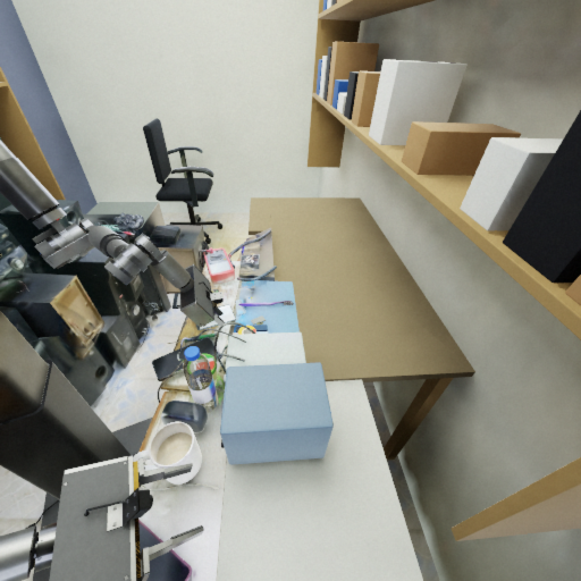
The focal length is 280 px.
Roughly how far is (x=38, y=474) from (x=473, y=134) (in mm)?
1352

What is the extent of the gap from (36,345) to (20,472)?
21.42 inches

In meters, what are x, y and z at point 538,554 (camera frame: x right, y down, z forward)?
(0.537, 0.571, 0.613)

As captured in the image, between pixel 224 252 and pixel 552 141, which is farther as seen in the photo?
pixel 224 252

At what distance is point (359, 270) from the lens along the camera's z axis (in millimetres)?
1132

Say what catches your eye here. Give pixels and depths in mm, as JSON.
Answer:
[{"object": "office chair", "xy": [186, 187], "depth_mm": 2384}, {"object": "blue-grey box", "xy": [262, 400], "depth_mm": 547}, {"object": "clear plastic bottle", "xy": [196, 382], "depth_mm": 588}]

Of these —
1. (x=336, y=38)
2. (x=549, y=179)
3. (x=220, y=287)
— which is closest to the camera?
(x=549, y=179)

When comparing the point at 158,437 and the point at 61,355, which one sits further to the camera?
the point at 61,355

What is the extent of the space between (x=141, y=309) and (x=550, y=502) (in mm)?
1828

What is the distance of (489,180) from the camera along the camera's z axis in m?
0.430

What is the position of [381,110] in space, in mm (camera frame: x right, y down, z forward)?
(261, -515, 811)

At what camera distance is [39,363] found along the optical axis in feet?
2.282

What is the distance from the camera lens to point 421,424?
107.2cm

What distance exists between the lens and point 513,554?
67.7cm

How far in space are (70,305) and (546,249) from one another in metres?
1.497

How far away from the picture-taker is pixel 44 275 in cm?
118.9

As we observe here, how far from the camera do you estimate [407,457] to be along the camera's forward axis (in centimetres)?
118.5

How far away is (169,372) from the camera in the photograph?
73.2cm
